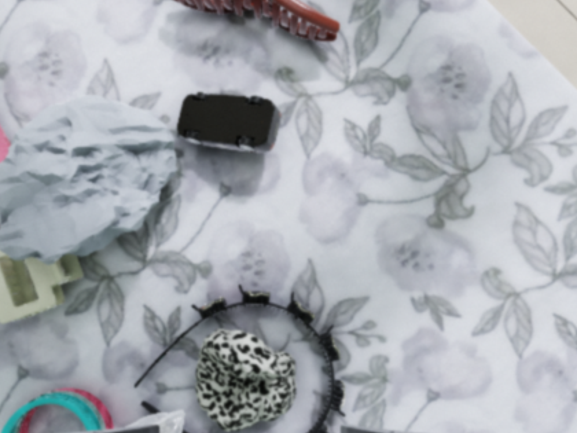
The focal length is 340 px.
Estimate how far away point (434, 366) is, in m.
0.248
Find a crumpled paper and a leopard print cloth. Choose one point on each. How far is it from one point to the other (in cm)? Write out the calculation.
Crumpled paper: at (74, 176), depth ≈ 20.1 cm
Leopard print cloth: at (257, 378), depth ≈ 21.8 cm
Gap across the image ≈ 16.6 cm
Depth gap = 21.8 - 20.1 = 1.7 cm
Straight-line distance = √(gap across the image² + depth gap²) = √(16.6² + 1.7²) = 16.7 cm
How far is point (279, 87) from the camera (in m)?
0.253
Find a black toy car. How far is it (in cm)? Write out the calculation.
Location: (253, 116)
Edge pixels: (225, 148), (232, 95)
Span in the image = √((232 - 225)² + (148 - 95)²) = 53 px
Physical span ≈ 3.5 cm
Distance = focal length · physical span / span in the image = 340 · 3.5 / 53 = 22.5 cm
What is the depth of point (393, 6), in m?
0.253
